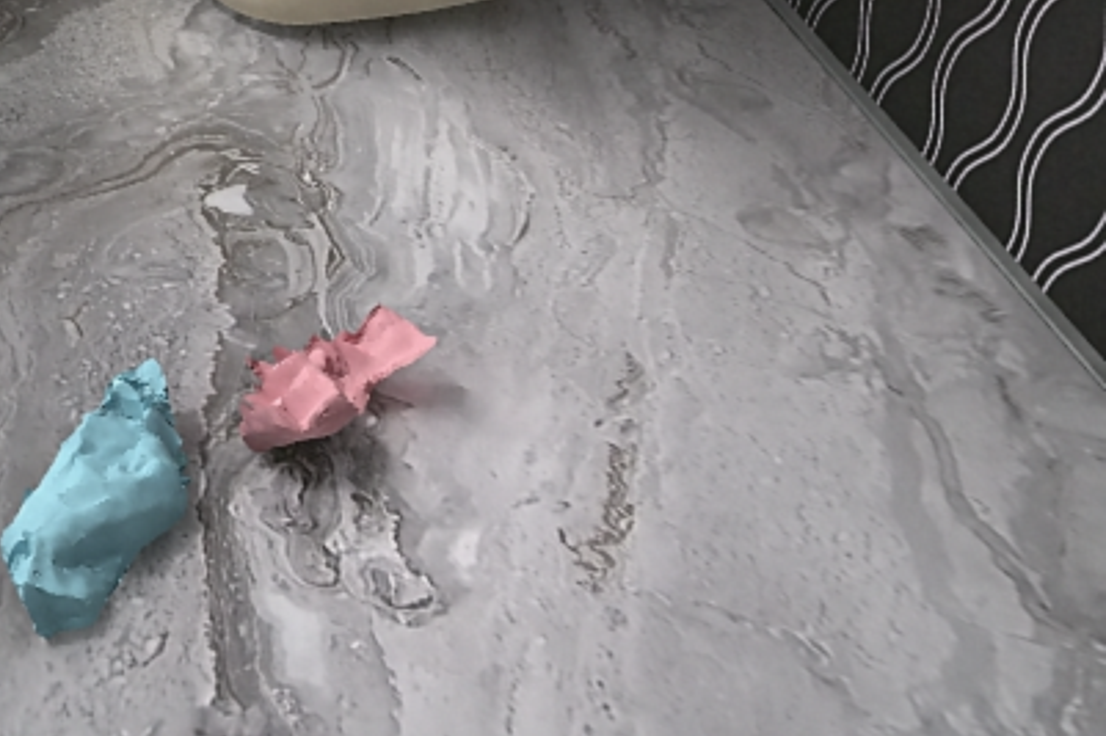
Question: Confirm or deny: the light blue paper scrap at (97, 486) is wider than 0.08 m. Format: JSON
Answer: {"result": false}

